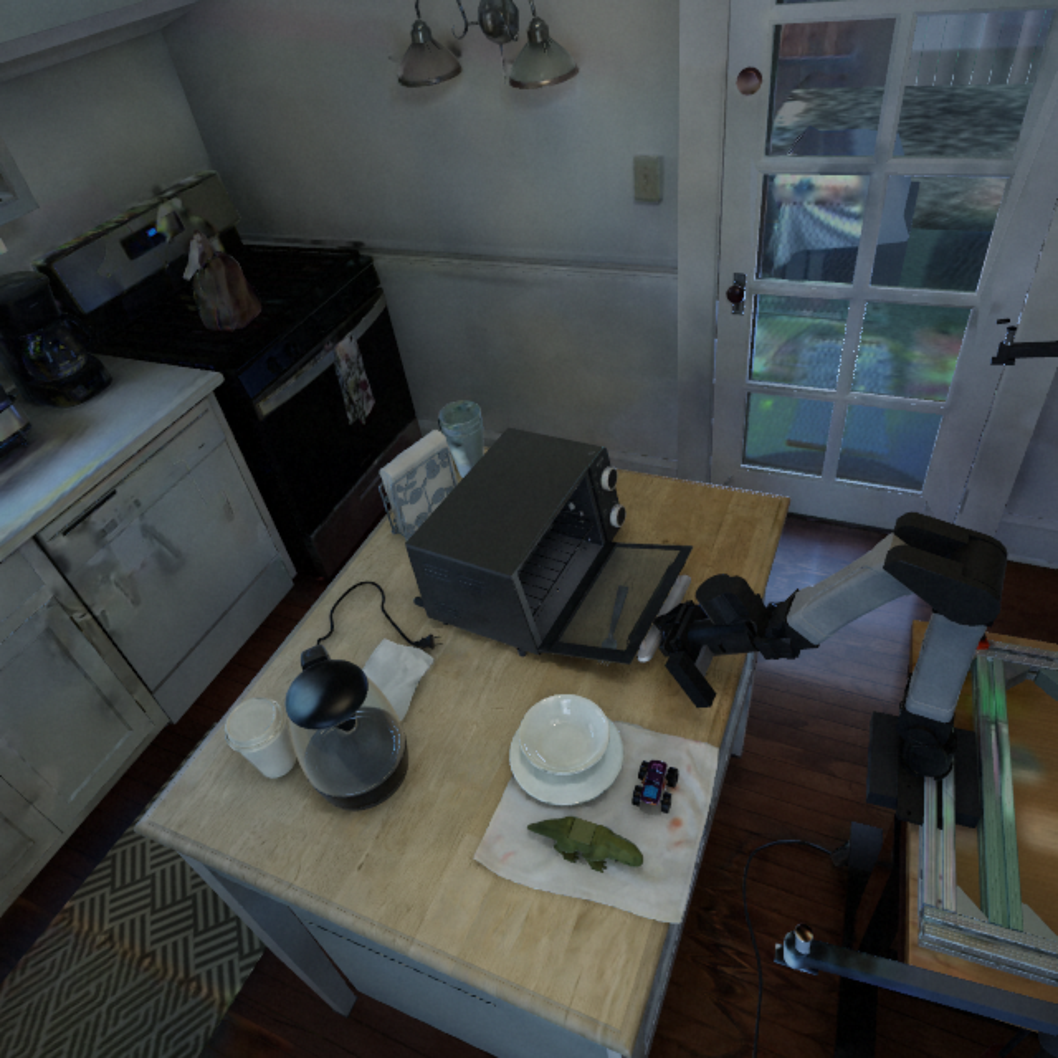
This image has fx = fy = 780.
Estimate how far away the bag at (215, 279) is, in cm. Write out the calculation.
Real size ≈ 15.5 cm
Edges: (193, 291), (241, 267)
Size in the image = √((241 − 193)² + (291 − 267)²) = 54 px
Depth = focal length × real size / size in the image = 780 × 15.5 / 54 = 223.9 cm
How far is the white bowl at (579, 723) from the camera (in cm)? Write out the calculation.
Real size ≈ 13.6 cm
Edges: (519, 733), (610, 733)
Size in the image = 610 − 519 = 91 px
Depth = focal length × real size / size in the image = 780 × 13.6 / 91 = 116.6 cm
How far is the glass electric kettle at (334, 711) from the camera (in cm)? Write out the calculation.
Real size ≈ 24.5 cm
Edges: (304, 651), (378, 799)
Size in the image = √((378 − 304)² + (799 − 651)²) = 165 px
Depth = focal length × real size / size in the image = 780 × 24.5 / 165 = 115.8 cm
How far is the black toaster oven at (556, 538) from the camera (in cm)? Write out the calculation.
Real size ≈ 39.3 cm
Edges: (513, 646), (596, 444)
Size in the image = √((596 − 513)² + (646 − 444)²) = 218 px
Depth = focal length × real size / size in the image = 780 × 39.3 / 218 = 140.6 cm
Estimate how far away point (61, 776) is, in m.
2.076
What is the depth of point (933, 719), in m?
1.016
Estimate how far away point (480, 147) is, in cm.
239.3
